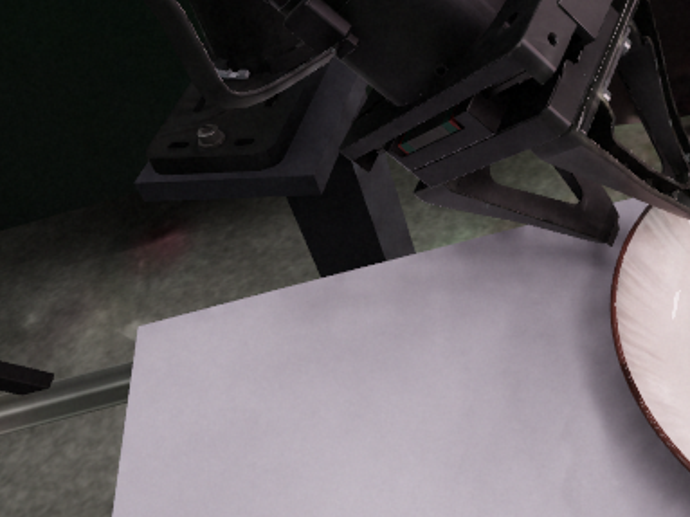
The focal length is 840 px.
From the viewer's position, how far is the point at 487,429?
0.914 ft

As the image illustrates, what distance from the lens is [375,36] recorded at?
23.3 centimetres

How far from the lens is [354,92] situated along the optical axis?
17.33 inches

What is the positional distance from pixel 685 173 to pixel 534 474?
4.34 inches

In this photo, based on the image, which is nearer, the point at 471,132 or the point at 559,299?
the point at 471,132

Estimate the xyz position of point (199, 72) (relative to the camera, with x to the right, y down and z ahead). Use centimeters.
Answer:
(-3.5, -4.6, 21.3)

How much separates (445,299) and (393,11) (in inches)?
5.19

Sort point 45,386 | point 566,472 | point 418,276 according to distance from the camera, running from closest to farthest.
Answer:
point 566,472, point 418,276, point 45,386

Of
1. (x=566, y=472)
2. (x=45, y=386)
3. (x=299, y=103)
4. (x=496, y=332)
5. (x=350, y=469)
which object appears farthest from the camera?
(x=45, y=386)

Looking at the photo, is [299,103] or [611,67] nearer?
[611,67]

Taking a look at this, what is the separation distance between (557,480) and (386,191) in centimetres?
31.9

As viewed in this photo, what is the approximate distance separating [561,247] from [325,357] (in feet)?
0.34

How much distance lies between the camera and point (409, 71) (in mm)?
238

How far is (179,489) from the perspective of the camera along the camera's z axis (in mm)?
299

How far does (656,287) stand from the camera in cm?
27.7

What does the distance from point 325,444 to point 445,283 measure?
81mm

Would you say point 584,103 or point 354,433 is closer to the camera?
point 584,103

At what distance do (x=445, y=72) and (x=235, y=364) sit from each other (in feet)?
0.50

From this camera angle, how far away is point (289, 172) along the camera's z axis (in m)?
0.40

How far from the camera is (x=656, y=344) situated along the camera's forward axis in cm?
26.3

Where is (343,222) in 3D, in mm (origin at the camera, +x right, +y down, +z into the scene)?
(0, -23, 534)

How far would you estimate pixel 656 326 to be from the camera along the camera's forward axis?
0.27m

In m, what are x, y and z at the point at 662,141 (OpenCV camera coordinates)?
(0.104, -0.039, 0.265)
